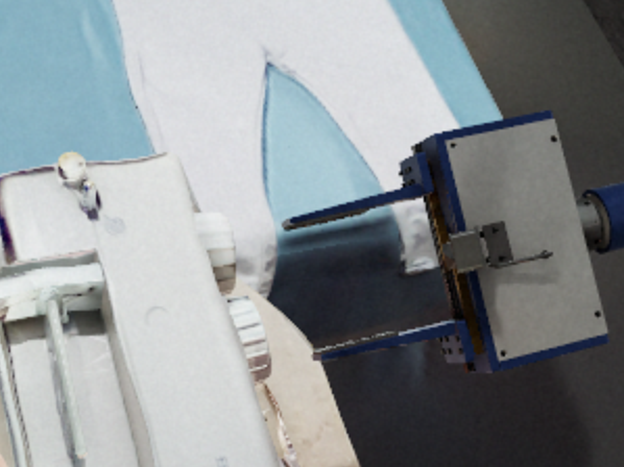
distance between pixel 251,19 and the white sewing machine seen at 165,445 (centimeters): 80.6
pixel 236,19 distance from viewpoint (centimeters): 132.2
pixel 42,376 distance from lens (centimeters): 63.3
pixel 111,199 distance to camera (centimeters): 66.8
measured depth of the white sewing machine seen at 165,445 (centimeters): 59.3
